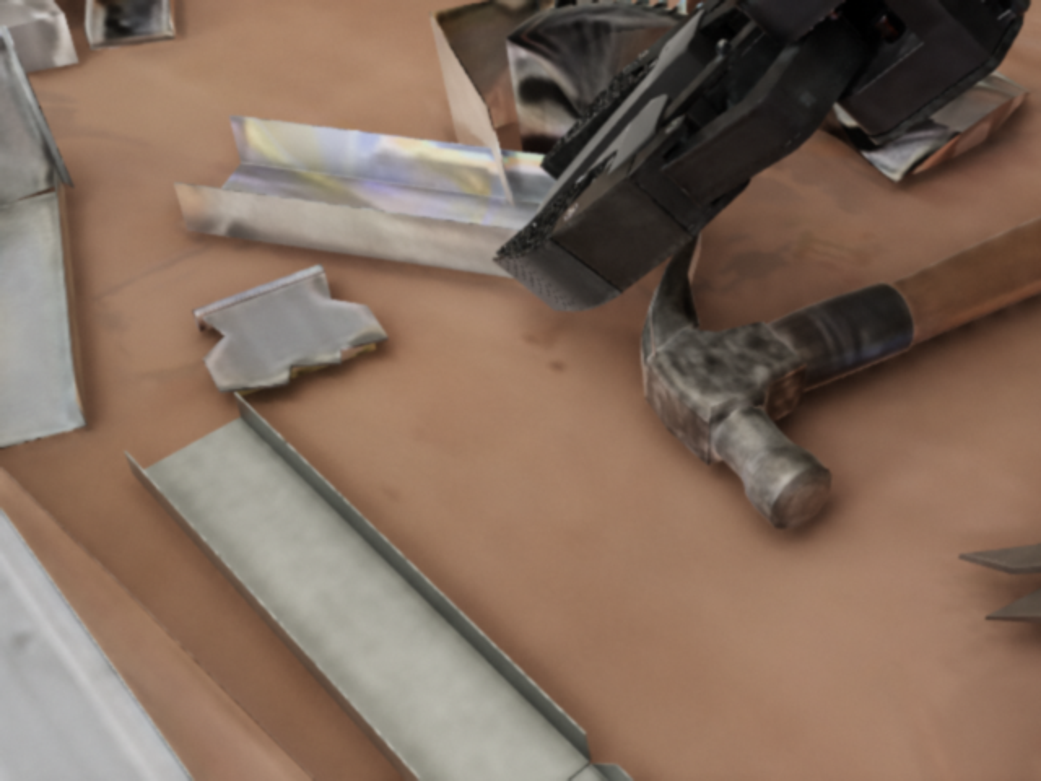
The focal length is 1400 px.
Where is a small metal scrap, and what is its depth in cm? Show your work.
Pixel: (301, 316)
Edge pixels: (203, 360), (359, 304)
Size in the image = sqrt((359 - 203)**2 + (360 - 304)**2) = 166 px
True size ~ 5.1 cm
Distance from the camera = focal length * true size / size in the image = 1400 * 5.1 / 166 = 43.0 cm
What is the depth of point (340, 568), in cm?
37.6
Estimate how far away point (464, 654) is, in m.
0.355
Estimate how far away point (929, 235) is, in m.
0.480
